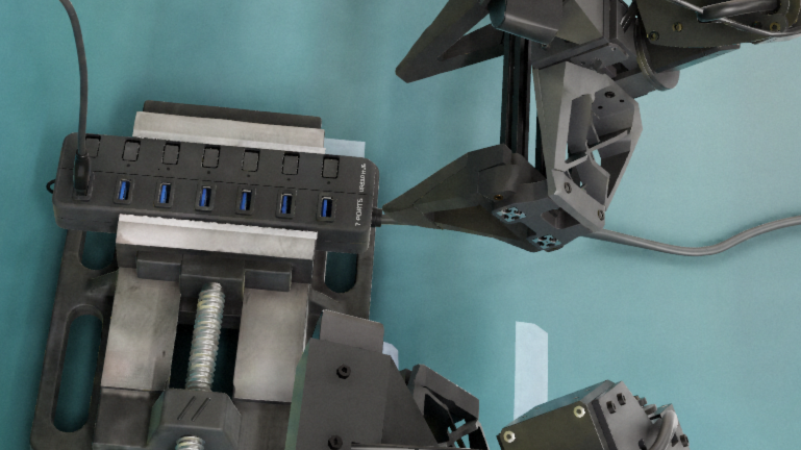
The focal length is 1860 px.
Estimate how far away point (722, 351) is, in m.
1.004
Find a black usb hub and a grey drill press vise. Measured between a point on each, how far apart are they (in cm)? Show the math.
Black usb hub: pixel (332, 191), depth ≈ 96.9 cm
Grey drill press vise: pixel (177, 433), depth ≈ 89.8 cm
Difference across the image ≈ 13.5 cm
Depth difference = 96.9 - 89.8 = 7.1 cm
Straight-line distance = √(difference across the image² + depth difference²) = √(13.5² + 7.1²) = 15.3 cm
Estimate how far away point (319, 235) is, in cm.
96.2
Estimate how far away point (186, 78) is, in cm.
107.0
